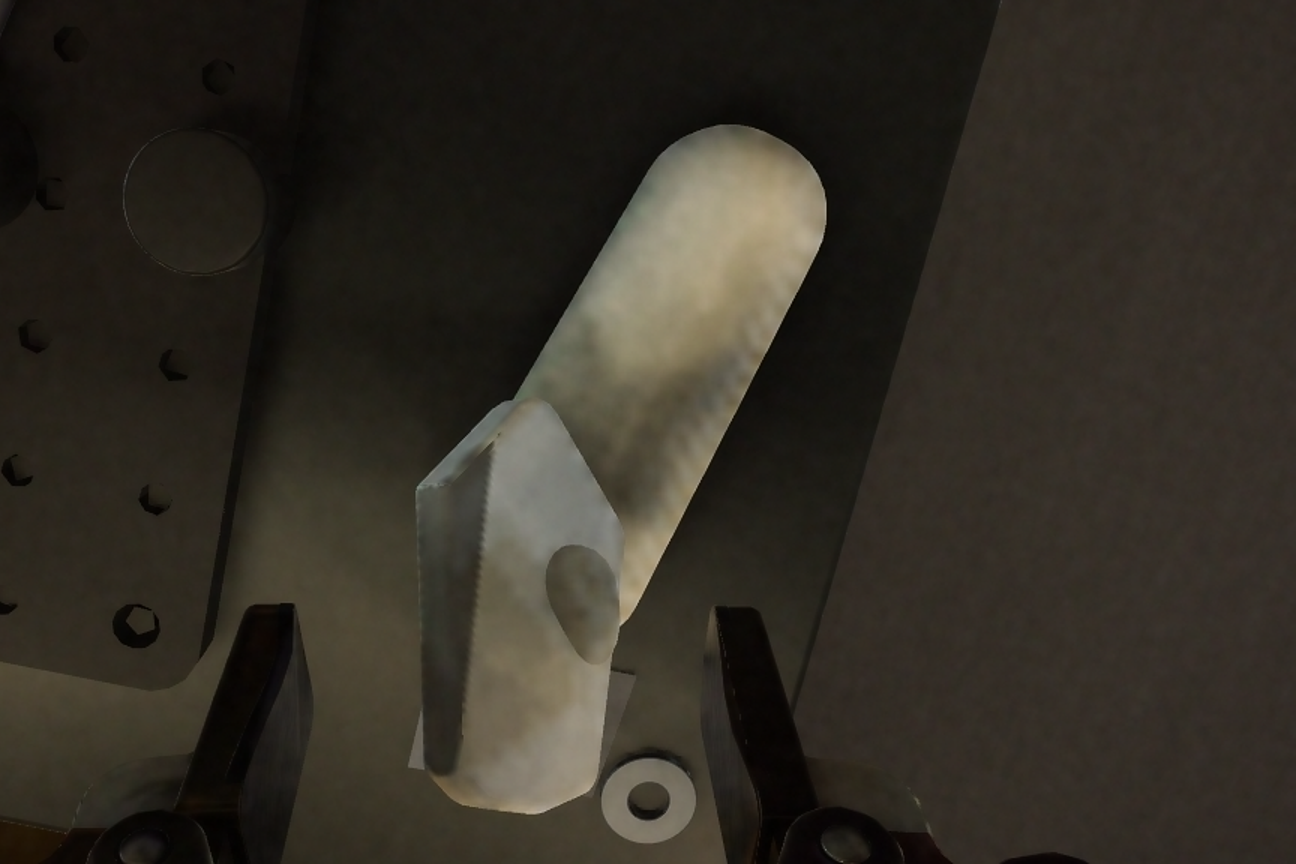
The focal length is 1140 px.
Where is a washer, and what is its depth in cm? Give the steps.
Location: (623, 771)
Edges: (600, 798), (697, 798)
Apparent size = 697 − 600 = 97 px
True size ≈ 2.0 cm
Distance from the camera = focal length × true size / apparent size = 1140 × 2.0 / 97 = 23.5 cm
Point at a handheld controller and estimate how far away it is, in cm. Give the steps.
Location: (585, 543)
Edges: (441, 788), (720, 124)
Apparent size = √((720 − 441)² + (788 − 124)²) = 720 px
True size ≈ 11.0 cm
Distance from the camera = focal length × true size / apparent size = 1140 × 11.0 / 720 = 17.4 cm
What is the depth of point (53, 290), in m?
0.202
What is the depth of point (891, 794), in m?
0.128
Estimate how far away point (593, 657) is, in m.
0.166
